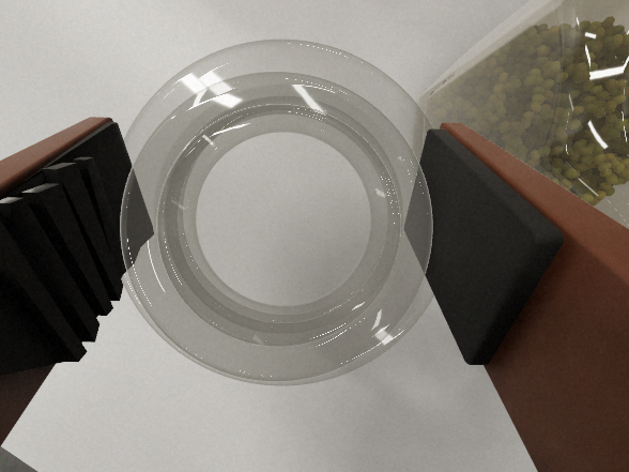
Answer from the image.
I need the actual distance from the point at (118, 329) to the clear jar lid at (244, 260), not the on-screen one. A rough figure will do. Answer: about 20 cm
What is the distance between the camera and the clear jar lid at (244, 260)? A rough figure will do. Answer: about 6 cm
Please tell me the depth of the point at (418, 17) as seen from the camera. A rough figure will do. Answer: about 20 cm
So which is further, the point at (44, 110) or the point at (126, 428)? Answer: the point at (126, 428)
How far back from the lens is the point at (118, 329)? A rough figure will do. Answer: about 21 cm
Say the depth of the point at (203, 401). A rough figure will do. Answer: about 22 cm
